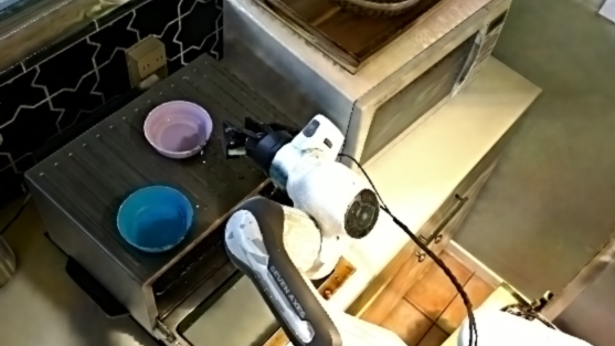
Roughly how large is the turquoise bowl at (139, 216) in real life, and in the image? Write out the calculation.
Actual span ≈ 11.8 cm
Edges: (126, 198), (184, 237)
Span in the image = √((184 − 126)² + (237 − 198)²) = 70 px
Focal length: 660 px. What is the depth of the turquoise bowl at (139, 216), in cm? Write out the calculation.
Distance = focal length × actual span ÷ span in the image = 660 × 11.8 ÷ 70 = 111.3 cm
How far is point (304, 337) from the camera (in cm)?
80.4
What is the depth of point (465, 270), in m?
2.48
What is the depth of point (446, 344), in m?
1.48
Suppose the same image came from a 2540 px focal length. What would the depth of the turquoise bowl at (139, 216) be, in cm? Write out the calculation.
Distance = focal length × actual span ÷ span in the image = 2540 × 11.8 ÷ 70 = 428.2 cm
